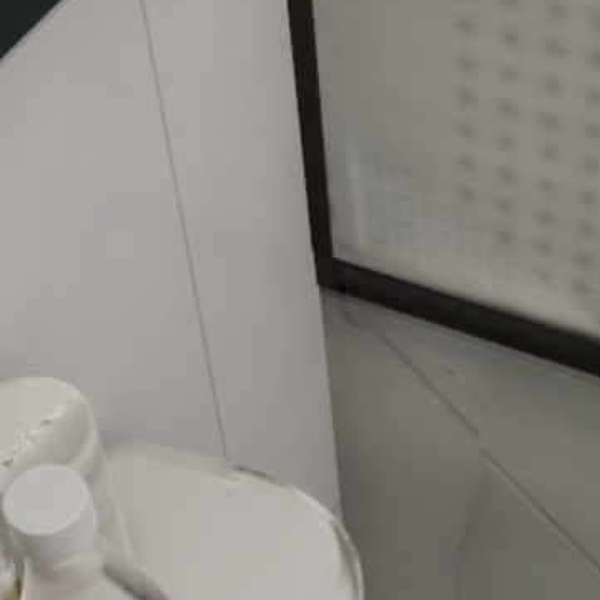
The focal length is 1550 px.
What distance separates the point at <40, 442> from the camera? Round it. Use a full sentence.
Along the camera's viewing axis, the point at <40, 442> is 67 cm out.
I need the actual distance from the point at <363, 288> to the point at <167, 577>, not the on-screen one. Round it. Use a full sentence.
The straight-line distance between the point at <363, 288> and the point at <167, 577> is 31 cm.
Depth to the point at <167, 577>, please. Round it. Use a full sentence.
In camera coordinates, the point at <167, 577> has a depth of 75 cm.
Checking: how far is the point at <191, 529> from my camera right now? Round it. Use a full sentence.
Seen from the camera, the point at <191, 529> lies at a depth of 77 cm.
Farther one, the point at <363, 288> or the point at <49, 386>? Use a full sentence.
Comparing the point at <363, 288> with the point at <49, 386>, the object at greater depth is the point at <363, 288>.
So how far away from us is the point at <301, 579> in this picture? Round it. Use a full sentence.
The distance from the camera to the point at <301, 579> is 75 cm.
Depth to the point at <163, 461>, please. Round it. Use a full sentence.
The scene depth at the point at <163, 461> is 80 cm.
